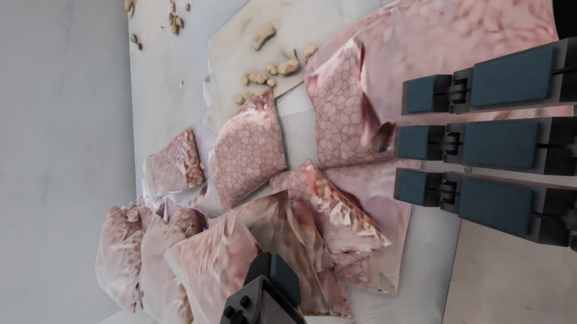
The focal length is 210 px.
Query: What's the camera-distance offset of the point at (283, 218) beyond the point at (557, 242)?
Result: 135 mm
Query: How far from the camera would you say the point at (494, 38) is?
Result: 176 mm
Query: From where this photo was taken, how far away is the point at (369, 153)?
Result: 240 mm
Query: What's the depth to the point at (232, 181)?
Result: 360 mm
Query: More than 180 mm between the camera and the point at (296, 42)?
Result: Yes
